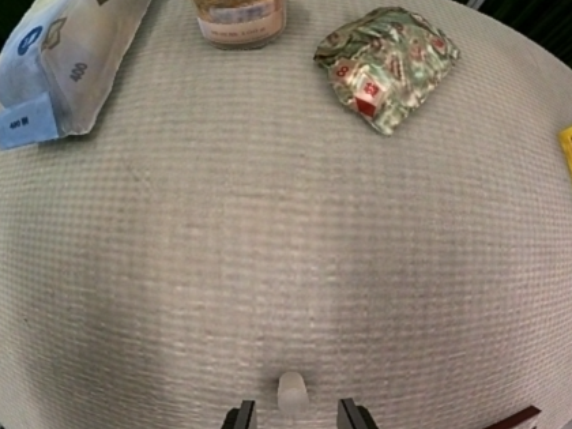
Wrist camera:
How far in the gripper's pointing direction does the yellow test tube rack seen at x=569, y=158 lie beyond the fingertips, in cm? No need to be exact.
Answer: 4cm.
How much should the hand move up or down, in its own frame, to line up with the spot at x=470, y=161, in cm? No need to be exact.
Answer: Up by 17cm.
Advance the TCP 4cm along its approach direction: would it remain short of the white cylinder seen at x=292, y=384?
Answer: No.
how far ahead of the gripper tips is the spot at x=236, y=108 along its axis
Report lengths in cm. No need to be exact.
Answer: 5cm.
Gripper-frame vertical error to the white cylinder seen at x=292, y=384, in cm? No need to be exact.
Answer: Up by 1cm.
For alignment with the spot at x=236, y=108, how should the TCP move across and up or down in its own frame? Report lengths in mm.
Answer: Left by 43mm / up by 197mm.
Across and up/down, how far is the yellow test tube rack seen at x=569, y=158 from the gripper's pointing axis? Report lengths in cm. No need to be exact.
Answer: Right by 35cm / up by 20cm.
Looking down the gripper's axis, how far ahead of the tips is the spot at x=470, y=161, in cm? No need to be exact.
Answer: 5cm.
